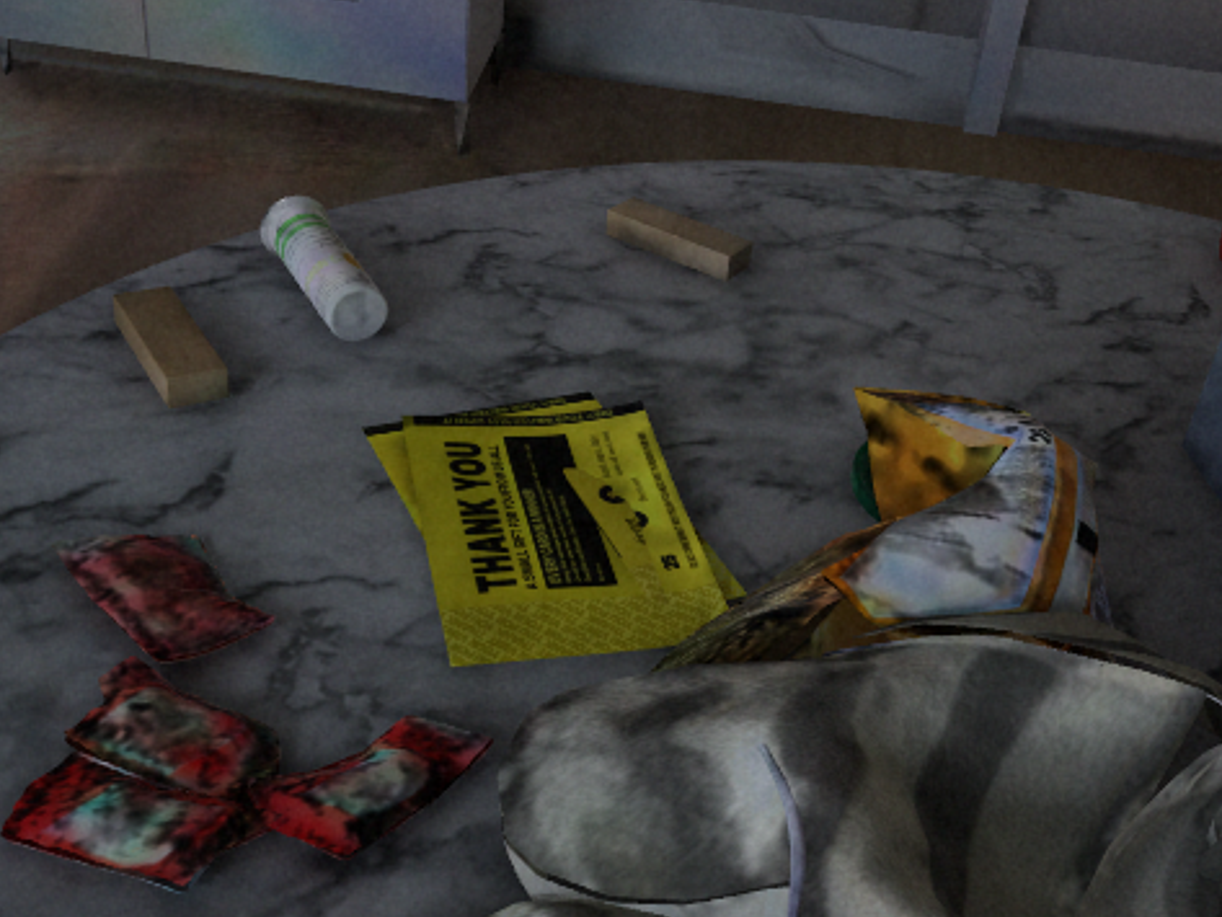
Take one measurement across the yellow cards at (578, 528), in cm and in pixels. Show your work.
Physical size ≈ 10.3 cm
Edge pixels: (426, 542), (689, 518)
Size in pixels = sqrt((689 - 426)^2 + (542 - 518)^2) = 264 px
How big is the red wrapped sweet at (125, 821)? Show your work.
Physical size ≈ 6.1 cm
Edge pixels: (25, 790), (226, 852)
Size in pixels = sqrt((226 - 25)^2 + (852 - 790)^2) = 210 px
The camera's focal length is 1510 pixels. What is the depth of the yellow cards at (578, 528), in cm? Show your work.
Distance = focal length * physical size / size in pixels = 1510 * 10.3 / 264 = 58.9 cm
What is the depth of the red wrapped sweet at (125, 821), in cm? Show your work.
Distance = focal length * physical size / size in pixels = 1510 * 6.1 / 210 = 43.9 cm
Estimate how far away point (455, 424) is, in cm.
62.9
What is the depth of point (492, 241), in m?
0.78
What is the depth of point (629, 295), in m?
0.76
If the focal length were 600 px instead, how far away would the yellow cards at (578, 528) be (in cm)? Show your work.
Distance = focal length * physical size / size in pixels = 600 * 10.3 / 264 = 23.4 cm
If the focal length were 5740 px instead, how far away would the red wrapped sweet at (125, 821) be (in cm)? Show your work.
Distance = focal length * physical size / size in pixels = 5740 * 6.1 / 210 = 166.7 cm
